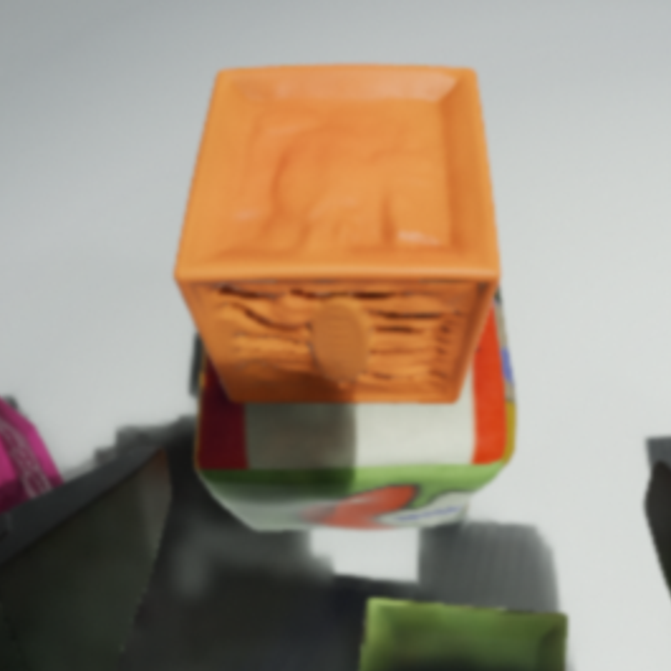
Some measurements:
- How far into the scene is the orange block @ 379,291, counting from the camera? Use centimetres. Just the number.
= 10.9
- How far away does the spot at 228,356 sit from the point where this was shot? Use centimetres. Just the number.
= 13.3
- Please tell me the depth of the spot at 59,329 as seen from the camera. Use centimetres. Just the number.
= 26.2
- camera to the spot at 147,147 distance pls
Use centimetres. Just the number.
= 30.9
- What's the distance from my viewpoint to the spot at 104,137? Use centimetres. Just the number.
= 31.5
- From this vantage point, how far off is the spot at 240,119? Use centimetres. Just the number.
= 12.6
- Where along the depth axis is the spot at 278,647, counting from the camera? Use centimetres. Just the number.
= 19.9
